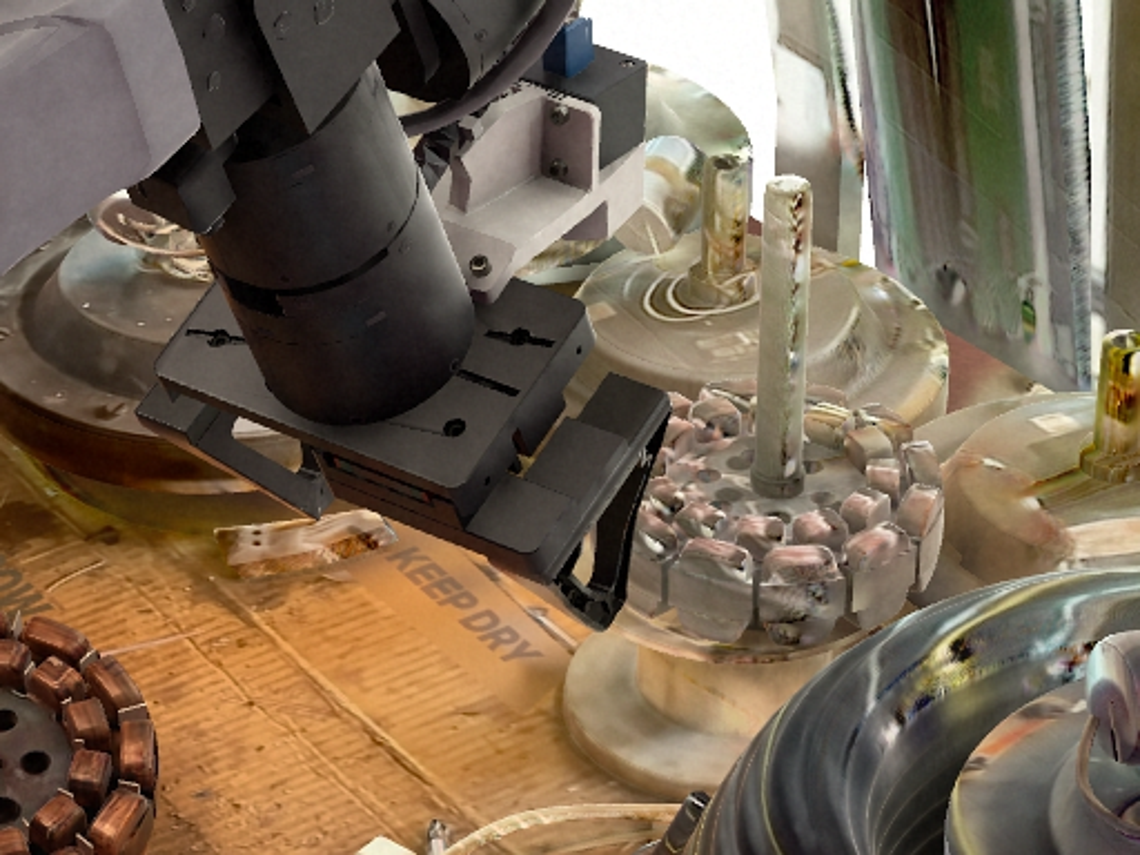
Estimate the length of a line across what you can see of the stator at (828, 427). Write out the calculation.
Real size: about 9.4 cm
Edges: (699, 395), (934, 454)
Apparent size = sqrt((934 - 699)^2 + (454 - 395)^2) = 242 px
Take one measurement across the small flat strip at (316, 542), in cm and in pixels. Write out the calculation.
Real size: about 7.0 cm
Edges: (223, 554), (396, 532)
Apparent size = sqrt((396 - 223)^2 + (554 - 532)^2) = 174 px
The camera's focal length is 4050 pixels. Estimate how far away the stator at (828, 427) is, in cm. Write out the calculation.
Distance from the camera = focal length * real size / apparent size = 4050 * 9.4 / 242 = 157.3 cm
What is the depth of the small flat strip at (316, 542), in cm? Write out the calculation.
Distance from the camera = focal length * real size / apparent size = 4050 * 7.0 / 174 = 162.9 cm
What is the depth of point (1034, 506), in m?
1.516
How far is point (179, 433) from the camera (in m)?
1.076
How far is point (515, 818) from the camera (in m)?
1.430
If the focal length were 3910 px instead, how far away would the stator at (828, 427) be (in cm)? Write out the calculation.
Distance from the camera = focal length * real size / apparent size = 3910 * 9.4 / 242 = 151.9 cm
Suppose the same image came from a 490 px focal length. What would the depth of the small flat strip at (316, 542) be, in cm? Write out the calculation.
Distance from the camera = focal length * real size / apparent size = 490 * 7.0 / 174 = 19.7 cm
